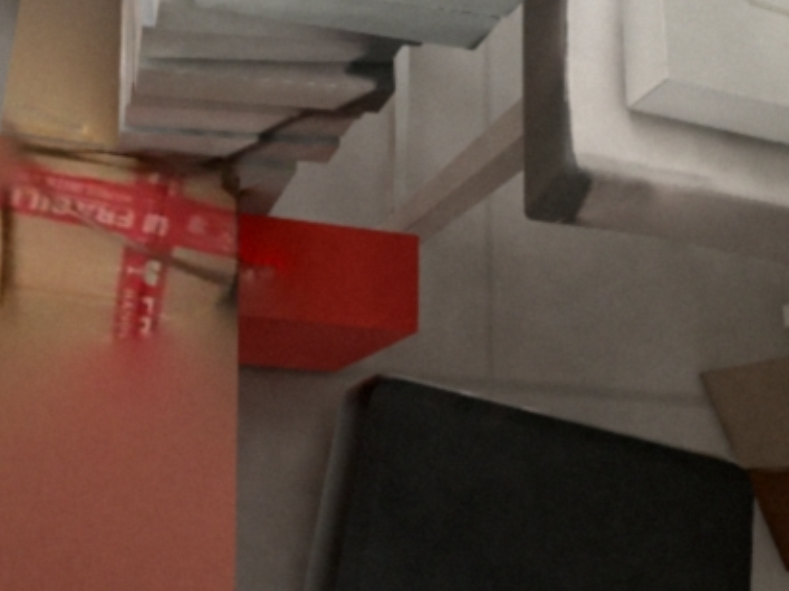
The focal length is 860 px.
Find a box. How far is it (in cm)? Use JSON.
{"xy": [344, 79], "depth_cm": 65.1}
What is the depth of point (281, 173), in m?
0.81
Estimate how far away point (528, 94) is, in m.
0.61
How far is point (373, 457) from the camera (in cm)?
101.6
